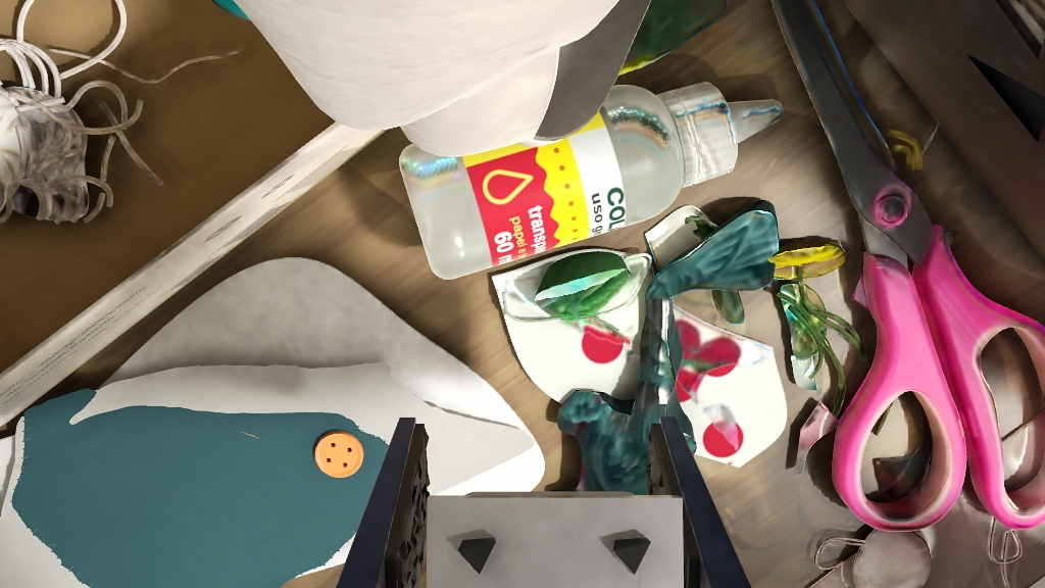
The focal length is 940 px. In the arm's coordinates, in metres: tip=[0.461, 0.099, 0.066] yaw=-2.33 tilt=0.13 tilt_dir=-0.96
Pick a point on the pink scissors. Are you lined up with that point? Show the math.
Pink scissors: at (925, 309)
Spot straight below the gripper: (528, 378)
Gap right in the image ≈ 0.115 m
Gap up in the image ≈ 0.022 m
Image right, in the arm's axes = (cos(yaw), sin(yaw)) = (cos(-2.33), sin(-2.33)) = (-0.688, -0.725)
Image up, in the arm's axes = (-sin(yaw), cos(yaw)) = (0.725, -0.688)
Move = gap right * image right + gap up * image up = 0.115 * (-0.688, -0.725) + 0.022 * (0.725, -0.688) = (-0.063, -0.099) m
Target = tip + move = (0.461, 0.099) + (-0.063, -0.099) = (0.398, 0.000) m
Distance to move = sqrt((-0.063)^2 + (-0.099)^2) = 0.117 m
Lined up (within 0.02 m)? 0.117 >= 0.02, so no
